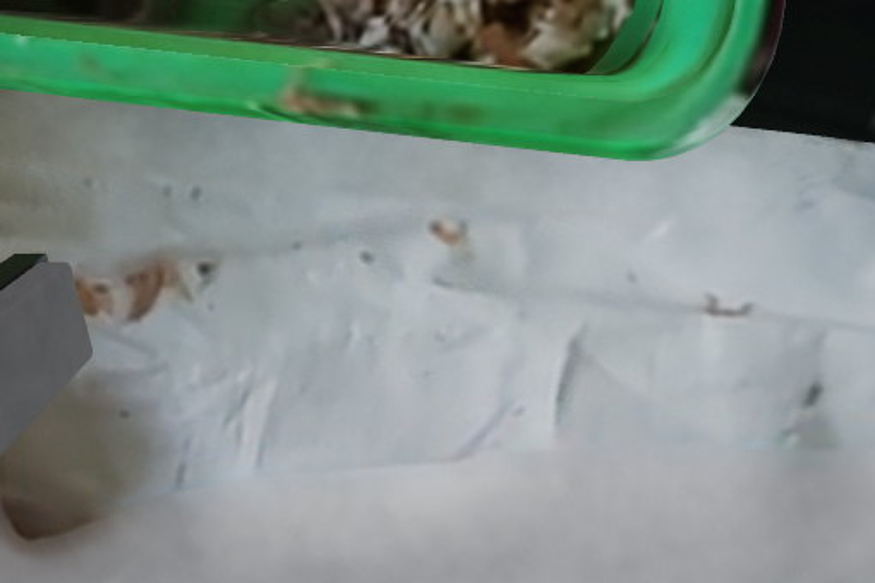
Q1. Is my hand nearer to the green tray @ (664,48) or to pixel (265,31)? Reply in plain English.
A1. Looks like the green tray.

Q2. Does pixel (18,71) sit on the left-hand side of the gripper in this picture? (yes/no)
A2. Yes

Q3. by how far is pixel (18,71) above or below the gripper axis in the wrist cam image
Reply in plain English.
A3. Go 0.8 cm up.

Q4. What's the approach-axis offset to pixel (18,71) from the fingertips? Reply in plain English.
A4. That'd be 11.5 cm.

